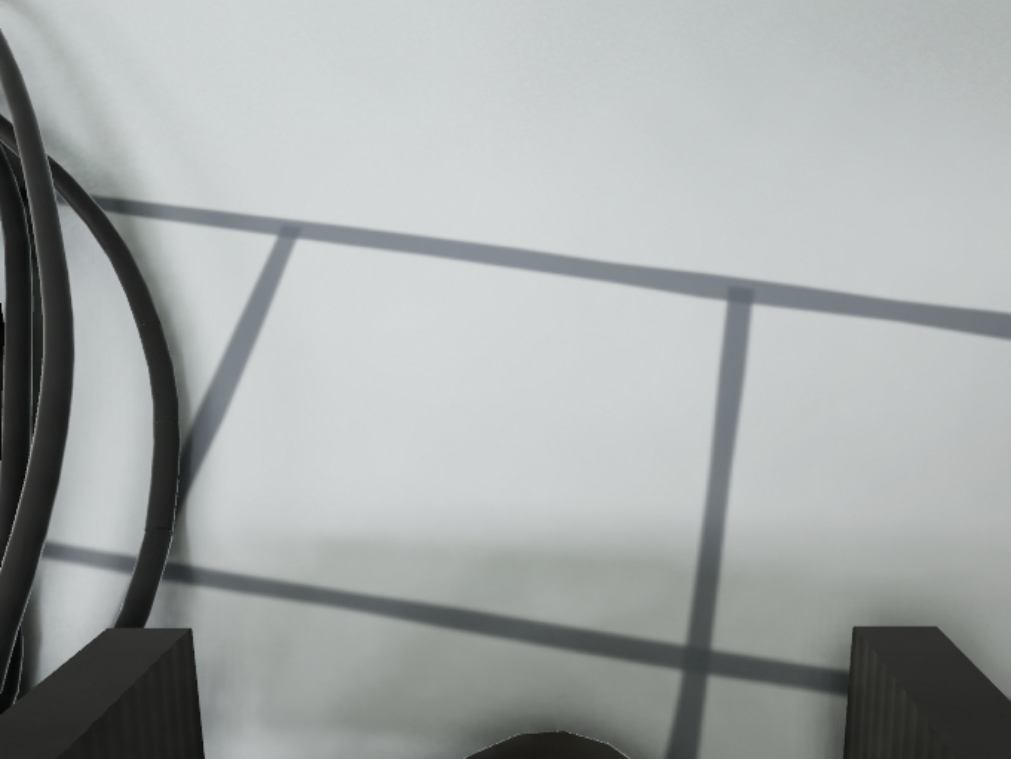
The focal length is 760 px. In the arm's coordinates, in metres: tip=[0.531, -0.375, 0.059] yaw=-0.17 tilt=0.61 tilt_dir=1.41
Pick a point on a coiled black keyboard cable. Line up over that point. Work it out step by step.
Coiled black keyboard cable: at (34, 487)
Where the gripper would land: (533, 724)
Gap right in the image ~ -0.054 m
Gap up in the image ~ 0.023 m
Image right, in the arm's axes = (cos(yaw), sin(yaw)) = (cos(-0.17), sin(-0.17)) = (0.986, -0.169)
Image up, in the arm's axes = (-sin(yaw), cos(yaw)) = (0.169, 0.986)
Move = gap right * image right + gap up * image up = -0.054 * (0.986, -0.169) + 0.023 * (0.169, 0.986) = (-0.049, 0.032) m
Goal = tip + move = (0.531, -0.375) + (-0.049, 0.032) = (0.482, -0.343) m
Length of the move = sqrt((-0.049)**2 + 0.032**2) = 0.059 m
Already lined up (within 0.02 m)? 0.059 >= 0.02, so no
